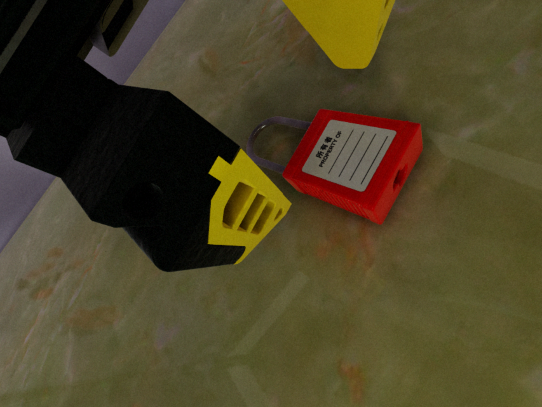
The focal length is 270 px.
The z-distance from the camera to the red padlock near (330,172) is 11.4cm.
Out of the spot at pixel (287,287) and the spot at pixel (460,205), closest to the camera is the spot at pixel (460,205).
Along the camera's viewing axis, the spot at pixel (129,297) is 17.7cm out.
